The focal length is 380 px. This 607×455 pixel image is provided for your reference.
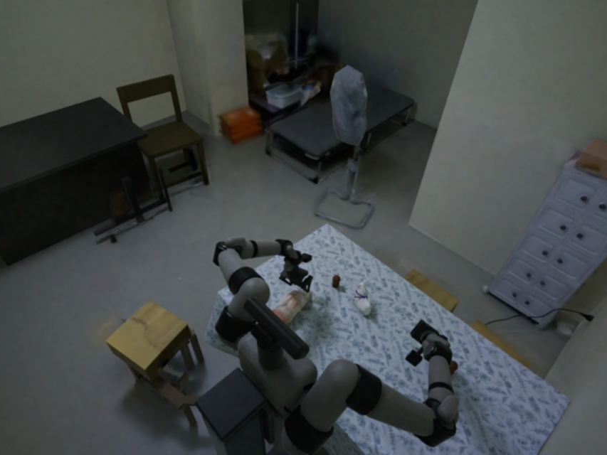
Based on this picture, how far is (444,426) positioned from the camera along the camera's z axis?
85.7 cm

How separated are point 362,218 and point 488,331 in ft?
4.584

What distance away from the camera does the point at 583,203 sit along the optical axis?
1950 millimetres

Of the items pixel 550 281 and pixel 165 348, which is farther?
pixel 550 281

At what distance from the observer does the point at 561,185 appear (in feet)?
6.497

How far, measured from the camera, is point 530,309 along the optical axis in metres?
2.445

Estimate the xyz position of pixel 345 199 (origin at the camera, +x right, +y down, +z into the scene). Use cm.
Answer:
(35.9, -24.5, 329.7)

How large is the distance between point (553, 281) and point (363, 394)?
1.968 meters

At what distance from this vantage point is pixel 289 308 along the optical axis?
4.978ft

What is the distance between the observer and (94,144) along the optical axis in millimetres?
2493

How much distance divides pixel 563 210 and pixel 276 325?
6.216 ft

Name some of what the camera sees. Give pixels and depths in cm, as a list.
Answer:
- black table (5,183): 215.2 cm
- stool (146,356): 173.5 cm
- wooden chair (176,146): 299.6 cm
- covered fan (352,123): 272.3 cm
- camp bed (319,156): 333.1 cm
- white cabinet (556,247): 215.2 cm

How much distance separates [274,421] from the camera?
0.950 metres

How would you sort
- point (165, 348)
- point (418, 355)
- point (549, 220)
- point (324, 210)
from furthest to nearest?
point (324, 210)
point (549, 220)
point (165, 348)
point (418, 355)

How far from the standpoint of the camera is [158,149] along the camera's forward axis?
2950 millimetres

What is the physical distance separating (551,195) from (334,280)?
4.180ft

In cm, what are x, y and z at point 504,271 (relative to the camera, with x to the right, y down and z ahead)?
(126.3, 27.6, 245.5)

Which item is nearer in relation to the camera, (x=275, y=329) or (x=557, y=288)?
(x=275, y=329)
